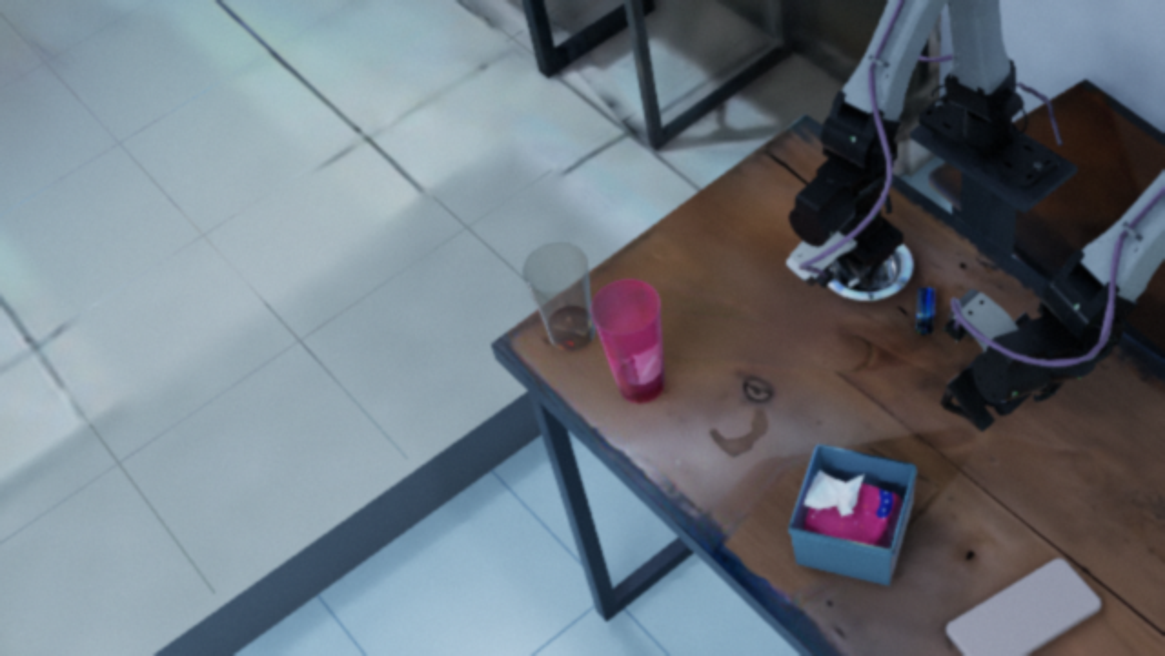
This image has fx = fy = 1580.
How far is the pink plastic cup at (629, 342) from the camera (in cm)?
196.9
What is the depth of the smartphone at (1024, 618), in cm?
174.3
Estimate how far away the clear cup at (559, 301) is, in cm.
214.0
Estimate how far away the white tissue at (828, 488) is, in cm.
178.6
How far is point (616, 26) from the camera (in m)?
3.356
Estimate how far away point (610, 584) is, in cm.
258.4
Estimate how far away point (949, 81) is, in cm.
204.1
